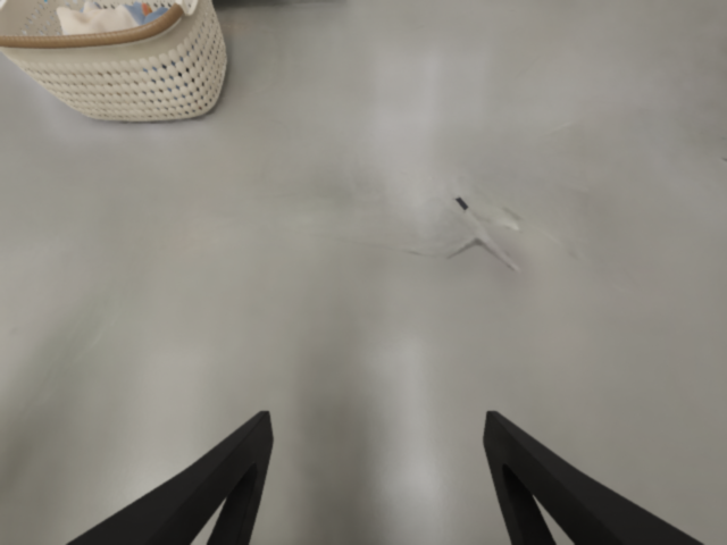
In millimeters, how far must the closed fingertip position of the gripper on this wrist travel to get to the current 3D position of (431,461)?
289

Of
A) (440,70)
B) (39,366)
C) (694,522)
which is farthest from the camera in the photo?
(440,70)

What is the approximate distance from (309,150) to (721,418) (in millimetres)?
628

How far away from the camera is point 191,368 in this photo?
37.8 centimetres

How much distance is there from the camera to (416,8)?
615mm

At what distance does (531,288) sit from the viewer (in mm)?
402

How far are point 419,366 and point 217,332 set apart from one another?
0.854 ft

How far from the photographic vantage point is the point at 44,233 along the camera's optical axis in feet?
1.484

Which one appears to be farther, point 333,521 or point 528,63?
point 528,63

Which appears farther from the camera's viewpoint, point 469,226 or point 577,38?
point 577,38

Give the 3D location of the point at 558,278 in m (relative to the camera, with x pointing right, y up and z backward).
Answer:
(0.260, -0.008, -0.406)

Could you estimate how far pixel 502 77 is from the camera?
21.25 inches

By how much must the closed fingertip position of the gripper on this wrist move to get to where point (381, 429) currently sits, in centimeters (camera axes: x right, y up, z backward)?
(1.5, -12.8, -24.5)

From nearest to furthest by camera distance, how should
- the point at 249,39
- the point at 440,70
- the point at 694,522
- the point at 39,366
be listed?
the point at 694,522, the point at 39,366, the point at 440,70, the point at 249,39

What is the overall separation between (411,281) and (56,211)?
0.547 metres

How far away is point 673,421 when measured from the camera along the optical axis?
34.3cm

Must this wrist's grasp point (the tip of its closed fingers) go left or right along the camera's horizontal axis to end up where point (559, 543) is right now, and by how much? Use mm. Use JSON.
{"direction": "right", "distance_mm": 193}

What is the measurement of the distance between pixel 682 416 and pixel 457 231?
0.330m

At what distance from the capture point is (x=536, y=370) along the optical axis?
366 millimetres

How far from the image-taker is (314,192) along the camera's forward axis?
1.525 feet

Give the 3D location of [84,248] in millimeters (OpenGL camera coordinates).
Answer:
(-404, 35, -442)

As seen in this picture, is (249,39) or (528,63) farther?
(249,39)

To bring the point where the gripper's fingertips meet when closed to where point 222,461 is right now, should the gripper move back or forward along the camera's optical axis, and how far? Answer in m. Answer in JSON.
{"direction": "back", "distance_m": 0.031}

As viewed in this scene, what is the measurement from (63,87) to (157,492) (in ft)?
2.098

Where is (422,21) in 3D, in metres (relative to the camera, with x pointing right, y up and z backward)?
(0.115, 0.496, -0.601)

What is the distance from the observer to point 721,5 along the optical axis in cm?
59.3

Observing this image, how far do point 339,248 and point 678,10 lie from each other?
81.6 centimetres
